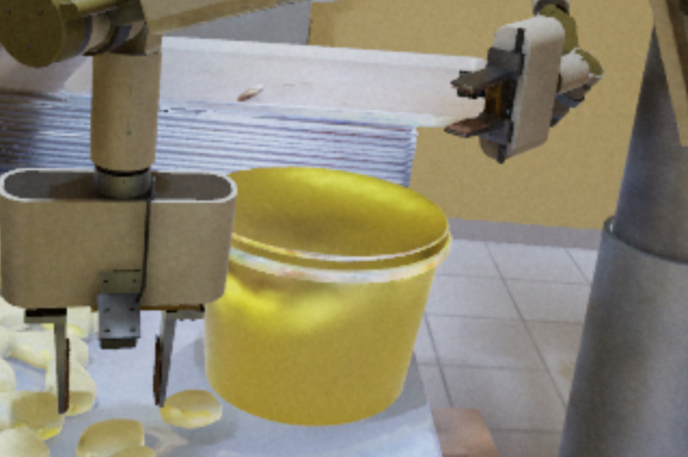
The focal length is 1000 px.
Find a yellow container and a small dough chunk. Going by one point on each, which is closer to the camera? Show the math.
Yellow container: at (406, 223), depth ≈ 83.7 cm
Small dough chunk: at (98, 436), depth ≈ 73.1 cm
Depths: 73.1 < 83.7
Answer: small dough chunk
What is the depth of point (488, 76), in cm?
102.8
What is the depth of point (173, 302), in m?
0.70
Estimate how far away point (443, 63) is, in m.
1.68
